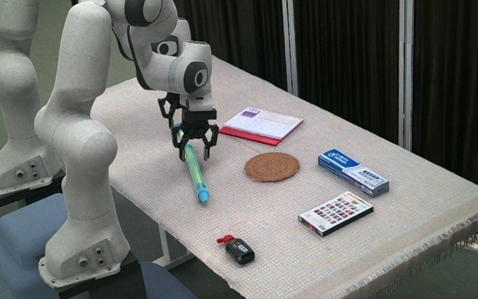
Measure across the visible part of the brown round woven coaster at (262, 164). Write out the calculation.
Physical span: about 15.8 cm
Opposite edges: (244, 167), (299, 167)
Span in pixels = 299 - 244 = 55 px
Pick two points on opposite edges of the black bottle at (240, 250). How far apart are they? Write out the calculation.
Physical span: about 5.0 cm
Opposite edges: (232, 258), (247, 244)
Span in pixels = sqrt((247 - 232)^2 + (258 - 244)^2) = 21 px
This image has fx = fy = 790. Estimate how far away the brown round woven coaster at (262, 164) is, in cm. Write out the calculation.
Distance from the camera = focal length * physical span / span in pixels = 790 * 15.8 / 55 = 226.9 cm
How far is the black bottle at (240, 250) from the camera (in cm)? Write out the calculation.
Distance from the camera = focal length * physical span / span in pixels = 790 * 5.0 / 21 = 188.1 cm
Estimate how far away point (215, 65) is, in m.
2.94
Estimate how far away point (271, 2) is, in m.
3.05
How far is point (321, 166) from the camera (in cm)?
224.8
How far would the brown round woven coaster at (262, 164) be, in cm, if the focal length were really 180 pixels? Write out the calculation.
Distance from the camera = focal length * physical span / span in pixels = 180 * 15.8 / 55 = 51.7 cm
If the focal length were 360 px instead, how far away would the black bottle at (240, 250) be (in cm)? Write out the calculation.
Distance from the camera = focal length * physical span / span in pixels = 360 * 5.0 / 21 = 85.7 cm
